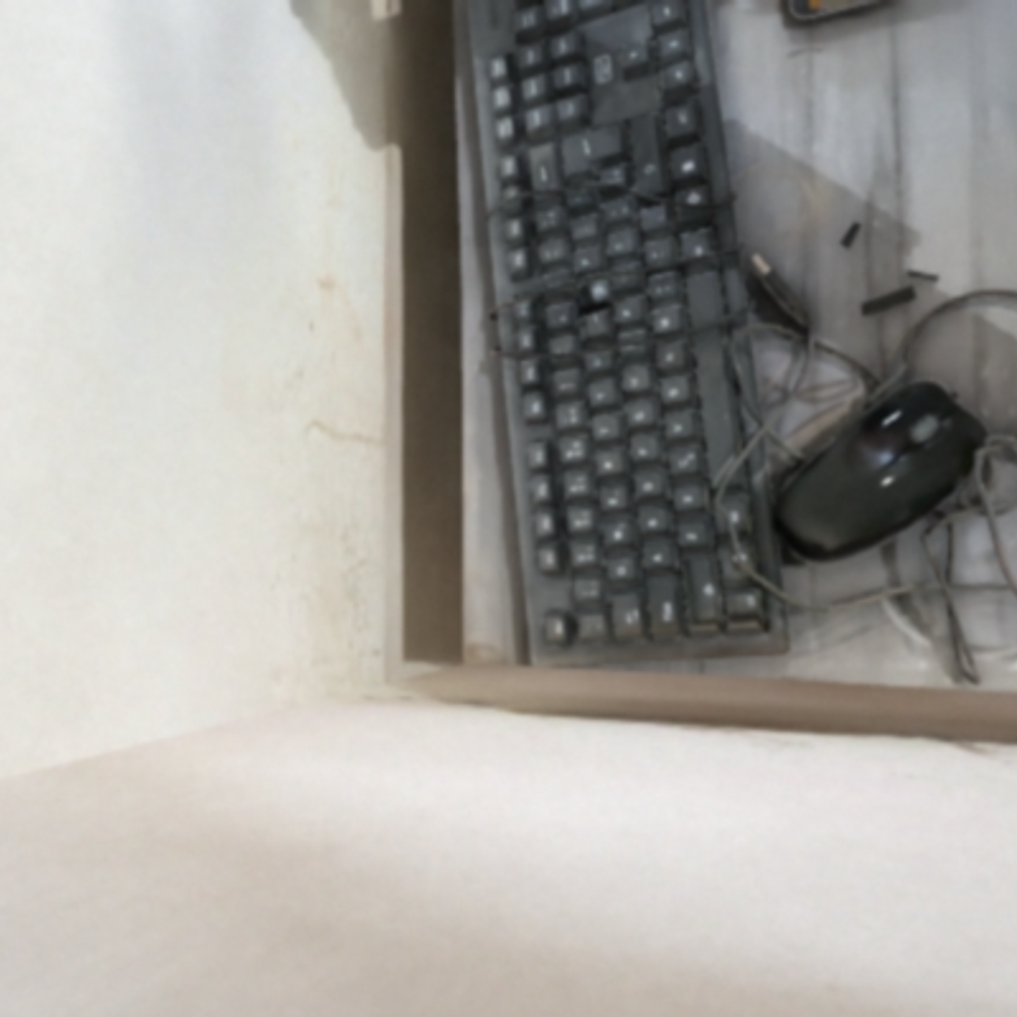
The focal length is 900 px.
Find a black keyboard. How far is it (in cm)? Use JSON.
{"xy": [649, 209], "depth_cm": 47.5}
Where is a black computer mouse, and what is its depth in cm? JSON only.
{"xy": [842, 502], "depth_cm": 41.5}
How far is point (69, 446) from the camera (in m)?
0.367
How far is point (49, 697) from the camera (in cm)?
35.4
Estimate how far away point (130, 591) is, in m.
0.399
